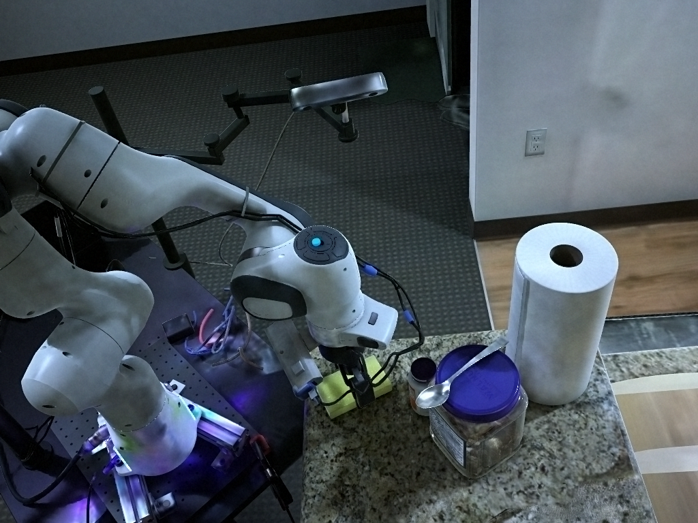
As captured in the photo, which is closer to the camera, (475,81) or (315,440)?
(315,440)

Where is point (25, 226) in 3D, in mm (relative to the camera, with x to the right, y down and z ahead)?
(-449, -49, 907)

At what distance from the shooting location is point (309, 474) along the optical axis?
101.4cm

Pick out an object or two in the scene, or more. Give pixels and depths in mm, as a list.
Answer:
- metal spoon (439, 393): 884 mm
- white paper towel roll (562, 312): 871 mm
- power brick (183, 328): 1506 mm

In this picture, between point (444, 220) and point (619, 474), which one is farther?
point (444, 220)

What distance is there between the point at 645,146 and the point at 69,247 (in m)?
1.928

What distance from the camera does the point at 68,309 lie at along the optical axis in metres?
1.003

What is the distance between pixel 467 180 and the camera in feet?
9.519

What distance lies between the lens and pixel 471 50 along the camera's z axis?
218.3 cm

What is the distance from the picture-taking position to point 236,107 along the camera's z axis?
140.1cm

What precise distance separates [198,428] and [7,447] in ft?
1.438

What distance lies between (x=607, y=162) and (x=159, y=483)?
1889 millimetres

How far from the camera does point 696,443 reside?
1062 mm

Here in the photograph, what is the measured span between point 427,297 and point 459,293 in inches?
4.87

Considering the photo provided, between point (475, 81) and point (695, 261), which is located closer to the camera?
point (475, 81)

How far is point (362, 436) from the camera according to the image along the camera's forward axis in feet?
3.438

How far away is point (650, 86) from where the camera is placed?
2148mm

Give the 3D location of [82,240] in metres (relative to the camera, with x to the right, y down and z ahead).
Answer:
(-0.707, -0.057, 1.730)
